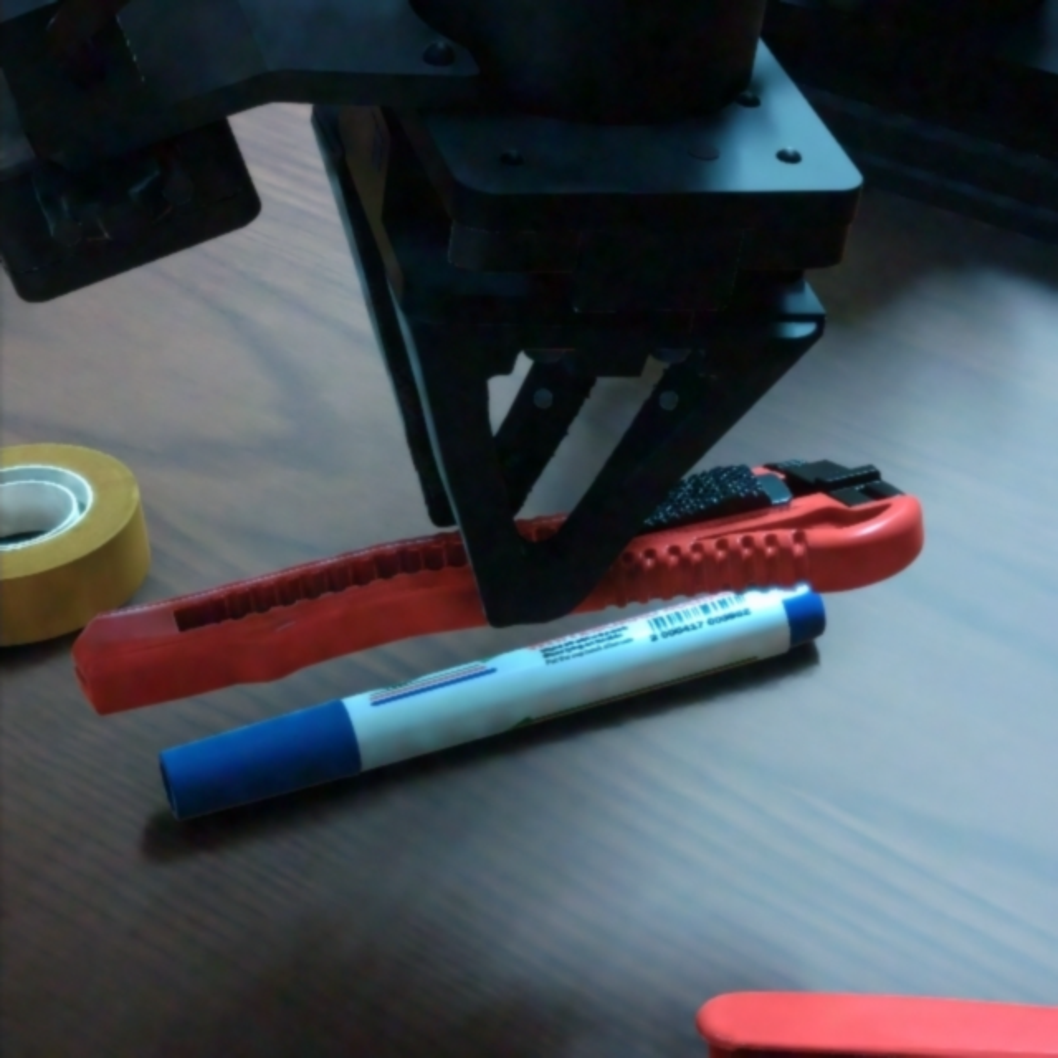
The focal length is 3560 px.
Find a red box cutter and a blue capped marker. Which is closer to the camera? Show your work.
Red box cutter: pixel (250, 617), depth: about 61.2 cm
Blue capped marker: pixel (471, 716), depth: about 71.2 cm
Compare the depths: 61.2 < 71.2
Answer: red box cutter
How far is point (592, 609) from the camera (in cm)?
62.0
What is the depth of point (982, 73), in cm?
85.6
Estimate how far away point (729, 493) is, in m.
0.624
